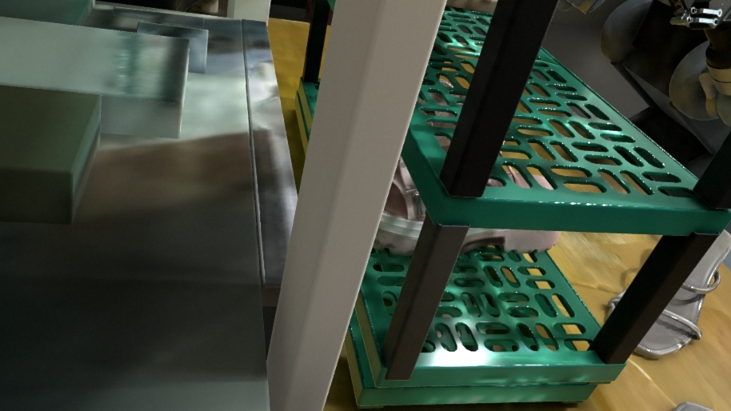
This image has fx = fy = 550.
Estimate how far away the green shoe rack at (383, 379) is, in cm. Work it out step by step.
Real size ≈ 25.2 cm
Edge pixels: (402, 159), (706, 251)
Size in pixels = √((706 − 402)² + (251 − 159)²) = 318 px
Distance = focal length × real size / size in pixels = 550 × 25.2 / 318 = 43.6 cm
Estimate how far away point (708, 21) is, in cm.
72.9
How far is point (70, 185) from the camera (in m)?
0.29
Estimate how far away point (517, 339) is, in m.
0.52
